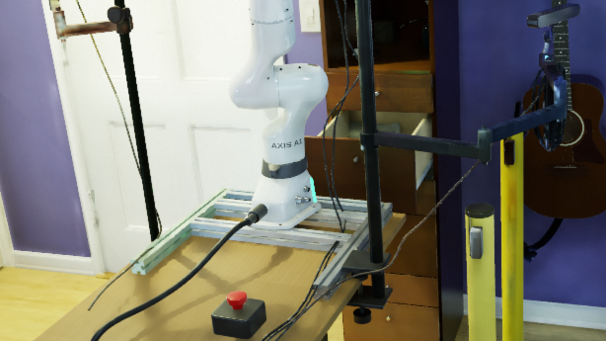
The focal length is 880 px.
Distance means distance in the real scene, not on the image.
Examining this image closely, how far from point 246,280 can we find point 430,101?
0.961 meters

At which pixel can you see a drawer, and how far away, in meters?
[390, 88], 2.766 meters

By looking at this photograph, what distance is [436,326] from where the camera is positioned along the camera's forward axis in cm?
303.4

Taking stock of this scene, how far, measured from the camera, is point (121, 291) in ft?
6.871

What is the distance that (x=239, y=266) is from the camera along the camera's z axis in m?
2.164

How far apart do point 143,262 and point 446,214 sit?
1231 mm

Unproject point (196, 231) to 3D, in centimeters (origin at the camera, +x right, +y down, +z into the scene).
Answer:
(-28.1, 16.2, 234.0)

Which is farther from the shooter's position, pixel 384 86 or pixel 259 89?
pixel 384 86

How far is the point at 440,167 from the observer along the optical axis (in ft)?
9.409

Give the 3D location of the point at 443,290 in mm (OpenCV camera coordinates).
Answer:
(488, 414, 3032)

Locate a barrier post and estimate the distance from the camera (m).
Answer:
(515, 244), 2.511 m

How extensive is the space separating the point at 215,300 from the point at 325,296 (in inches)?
9.99

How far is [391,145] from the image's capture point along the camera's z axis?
189.6cm

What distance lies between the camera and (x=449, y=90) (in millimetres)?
2934

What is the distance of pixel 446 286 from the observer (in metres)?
3.079

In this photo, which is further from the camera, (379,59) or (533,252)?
(533,252)

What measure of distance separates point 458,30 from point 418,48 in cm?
16.7

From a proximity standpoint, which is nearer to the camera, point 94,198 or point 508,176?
point 508,176

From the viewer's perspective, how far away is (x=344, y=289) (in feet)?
6.615
